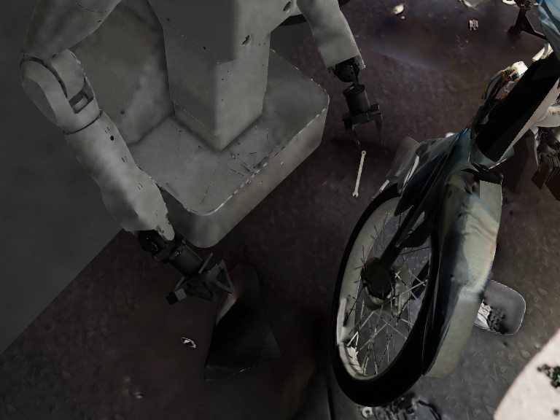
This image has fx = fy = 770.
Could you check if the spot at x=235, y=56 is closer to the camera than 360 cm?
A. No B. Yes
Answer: B. Yes
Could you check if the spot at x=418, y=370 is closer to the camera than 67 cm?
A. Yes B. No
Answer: B. No
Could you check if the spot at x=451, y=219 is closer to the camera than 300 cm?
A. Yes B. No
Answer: A. Yes
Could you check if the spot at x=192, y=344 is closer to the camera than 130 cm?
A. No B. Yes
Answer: A. No
